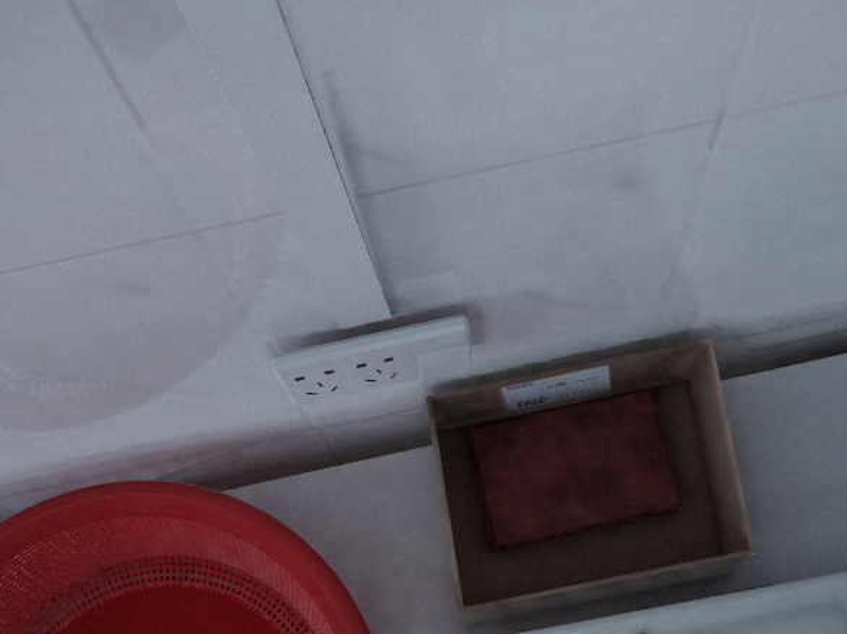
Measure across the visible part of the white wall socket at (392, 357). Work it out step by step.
Real span ≈ 11.7 cm
Opposite edges: (280, 382), (470, 341)
Span in pixels = √((470 − 280)² + (382 − 341)²) = 194 px
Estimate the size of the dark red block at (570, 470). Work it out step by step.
Real span ≈ 14.4 cm
Opposite edges: (477, 491), (666, 449)
Span in pixels = √((666 − 477)² + (491 − 449)²) = 194 px
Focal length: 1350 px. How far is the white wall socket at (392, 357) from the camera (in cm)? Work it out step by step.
Depth = focal length × real span / span in pixels = 1350 × 11.7 / 194 = 81.4 cm
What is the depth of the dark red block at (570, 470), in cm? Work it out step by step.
Depth = focal length × real span / span in pixels = 1350 × 14.4 / 194 = 100.2 cm
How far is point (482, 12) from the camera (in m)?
0.498
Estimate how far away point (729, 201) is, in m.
0.743
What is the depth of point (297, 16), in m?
0.474
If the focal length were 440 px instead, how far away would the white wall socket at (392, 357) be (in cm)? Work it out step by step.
Depth = focal length × real span / span in pixels = 440 × 11.7 / 194 = 26.5 cm
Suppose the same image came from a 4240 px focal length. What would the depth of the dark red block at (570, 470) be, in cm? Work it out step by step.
Depth = focal length × real span / span in pixels = 4240 × 14.4 / 194 = 314.7 cm
